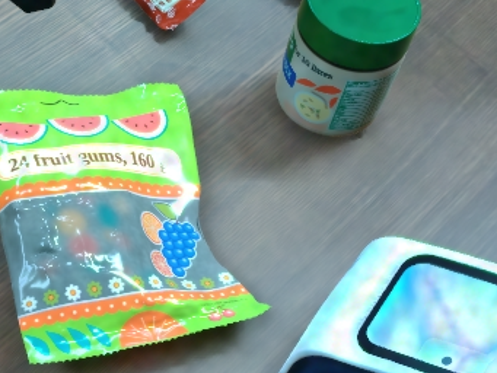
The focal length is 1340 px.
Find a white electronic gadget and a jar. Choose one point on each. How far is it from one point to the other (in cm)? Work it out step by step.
White electronic gadget: at (388, 343), depth ≈ 67.5 cm
Jar: at (334, 96), depth ≈ 77.9 cm
Gap in the image plane ≈ 13.8 cm
Depth gap = 77.9 − 67.5 = 10.4 cm
Total distance = √(gap in the image plane² + depth gap²) = √(13.8² + 10.4²) = 17.3 cm
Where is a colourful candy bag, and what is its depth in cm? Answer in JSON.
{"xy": [124, 265], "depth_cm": 70.8}
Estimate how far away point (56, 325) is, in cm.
69.1
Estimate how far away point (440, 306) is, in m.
0.688
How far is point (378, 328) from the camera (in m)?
0.670
